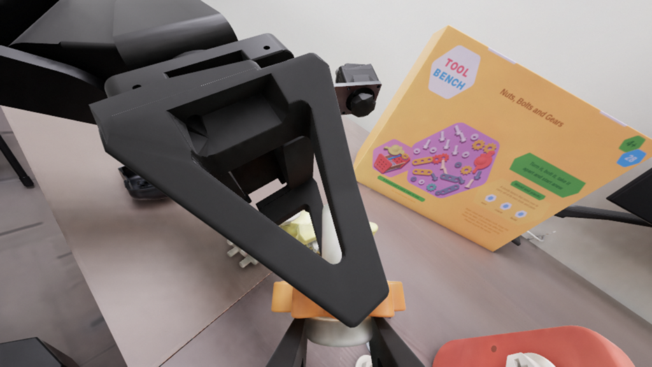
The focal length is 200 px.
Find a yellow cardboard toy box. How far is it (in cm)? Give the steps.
Position in the image: (529, 144)
Edges: (392, 96), (577, 200)
Span in pixels = sqrt((577 - 392)^2 + (200 - 96)^2) = 212 px
Real span ≈ 39.4 cm
Distance from the camera = focal length * real span / span in pixels = 200 * 39.4 / 212 = 37.2 cm
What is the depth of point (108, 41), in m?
0.105
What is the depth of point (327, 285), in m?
0.051
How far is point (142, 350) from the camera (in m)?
0.150
